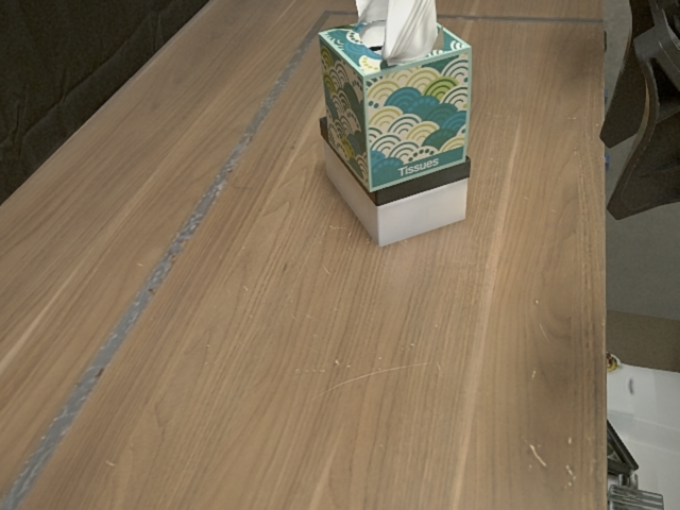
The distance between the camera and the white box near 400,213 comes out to 74 centimetres.
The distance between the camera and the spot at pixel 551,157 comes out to 87 centimetres.
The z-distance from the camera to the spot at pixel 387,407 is 60 centimetres.
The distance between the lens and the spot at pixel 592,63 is 104 centimetres.
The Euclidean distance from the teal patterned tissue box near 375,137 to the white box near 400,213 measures 11 centimetres.
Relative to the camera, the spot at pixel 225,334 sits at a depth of 68 centimetres.
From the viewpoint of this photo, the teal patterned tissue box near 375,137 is 66 centimetres away.
